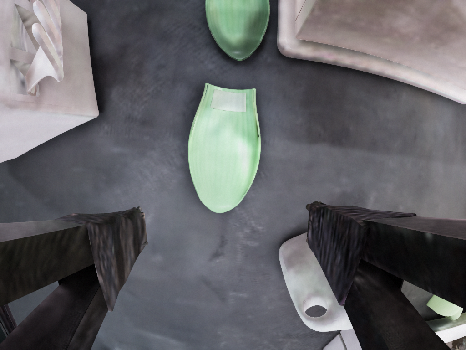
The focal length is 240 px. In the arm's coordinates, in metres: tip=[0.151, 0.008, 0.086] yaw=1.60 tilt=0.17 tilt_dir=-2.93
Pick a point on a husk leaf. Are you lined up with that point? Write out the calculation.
Husk leaf: at (218, 154)
Going straight down, the gripper lands at: (231, 181)
Gap right in the picture ~ -0.007 m
Gap up in the picture ~ 0.014 m
Picture right, in the arm's axes = (cos(yaw), sin(yaw)) = (cos(1.60), sin(1.60)) = (-0.029, 1.000)
Picture up, in the arm's axes = (-sin(yaw), cos(yaw)) = (-1.000, -0.029)
Move = gap right * picture right + gap up * picture up = -0.007 * (-0.029, 1.000) + 0.014 * (-1.000, -0.029) = (-0.014, -0.007) m
New position = tip + move = (0.151, 0.008) + (-0.014, -0.007) = (0.137, 0.001) m
Length of the move = sqrt((-0.014)**2 + (-0.007)**2) = 0.016 m
Lined up (within 0.02 m)? 0.016 < 0.02, so yes
